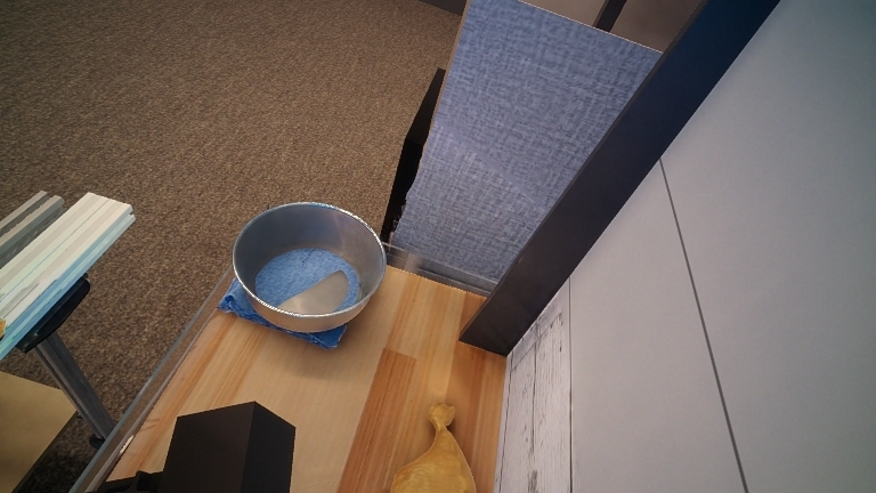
Prompt: To pick up the silver metal pot, how wide is it across (cm)? A rough figure will do.
Response: Around 12 cm, I'd say.

Prompt: Compute the depth of the cloth seen at (314, 267) in camera coordinates. Measure in cm. A rough figure will do.
Response: Around 40 cm.

